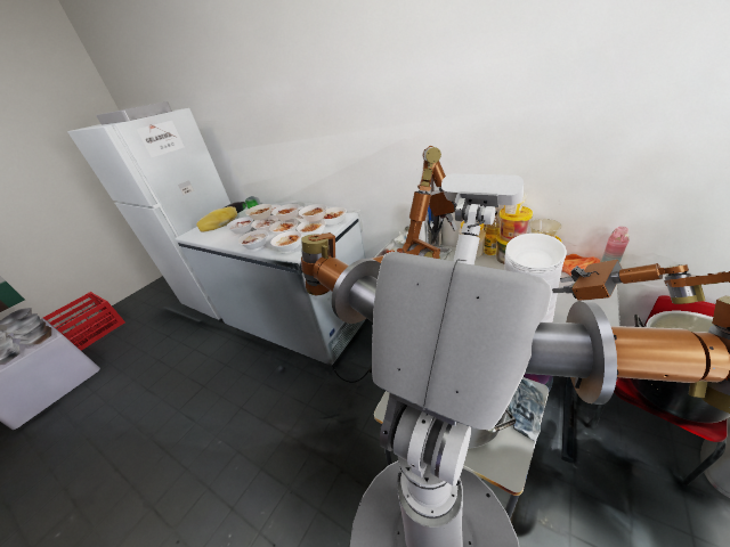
Question: Which is closest to the camera between the white container at [551, 251] and the red chair at [626, 388]?
Answer: the white container

Question: From the red chair at [626, 388], how far is the spot at pixel [209, 217]? In feet, please.
Answer: about 8.2 ft

Question: If I'm looking through this camera, how far away is the meal at [288, 237]? In feet, please.
Answer: about 5.7 ft

Question: Do you think the spot at pixel [546, 86] or the spot at pixel [427, 503] is closer to the camera?
Answer: the spot at pixel [427, 503]

Question: Camera distance of the spot at pixel [688, 230]? In feet, please.
Answer: about 4.0 ft

Question: Work out how much farther the spot at pixel [348, 128] lies from the camera than the spot at pixel [690, 253] does. In feet, please.
Answer: about 1.6 ft

Question: Relative to the camera, is the spot at pixel [209, 217] nearer than the spot at pixel [390, 92]? (Y/N)
Answer: N

